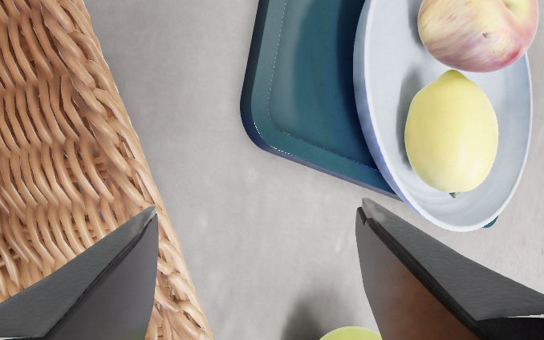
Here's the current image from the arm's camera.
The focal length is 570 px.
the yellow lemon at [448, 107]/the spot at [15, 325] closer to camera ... The spot at [15, 325].
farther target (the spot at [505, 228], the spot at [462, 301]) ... The spot at [505, 228].
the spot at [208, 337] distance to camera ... 212 millimeters.
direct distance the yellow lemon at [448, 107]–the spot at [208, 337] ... 212 millimeters.
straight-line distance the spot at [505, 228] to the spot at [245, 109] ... 295 millimeters.
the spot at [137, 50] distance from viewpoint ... 271 millimeters.
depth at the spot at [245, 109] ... 306 millimeters.
